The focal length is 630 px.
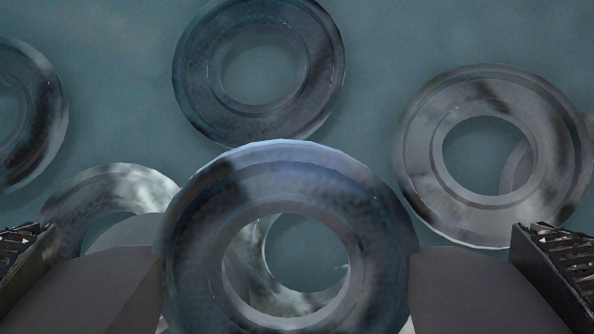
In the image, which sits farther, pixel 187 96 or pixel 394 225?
pixel 187 96

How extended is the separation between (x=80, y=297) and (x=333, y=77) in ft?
0.315

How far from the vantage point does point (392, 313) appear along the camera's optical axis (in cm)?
11.5

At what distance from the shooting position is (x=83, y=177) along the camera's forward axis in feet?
0.549

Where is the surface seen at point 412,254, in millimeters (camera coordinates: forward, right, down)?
(109, 20, 15)

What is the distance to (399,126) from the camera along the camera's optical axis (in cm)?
15.8

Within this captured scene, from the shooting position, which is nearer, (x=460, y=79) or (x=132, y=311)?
(x=132, y=311)

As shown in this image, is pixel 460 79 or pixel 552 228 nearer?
pixel 552 228

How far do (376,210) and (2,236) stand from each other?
62mm

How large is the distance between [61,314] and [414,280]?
2.19 inches

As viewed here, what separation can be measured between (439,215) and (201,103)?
7.0 centimetres

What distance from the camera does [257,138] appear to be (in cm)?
16.5

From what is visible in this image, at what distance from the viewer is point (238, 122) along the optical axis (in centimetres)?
17.0

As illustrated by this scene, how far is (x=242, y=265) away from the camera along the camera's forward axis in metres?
0.154

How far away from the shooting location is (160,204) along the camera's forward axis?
0.549 ft

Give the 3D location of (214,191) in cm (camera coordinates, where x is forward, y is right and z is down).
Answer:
(10.9, -1.4, 0.4)

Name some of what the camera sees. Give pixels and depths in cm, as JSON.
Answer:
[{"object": "blue-grey ring", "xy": [209, 306], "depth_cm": 11.6}]

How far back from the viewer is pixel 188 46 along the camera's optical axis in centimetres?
17.5
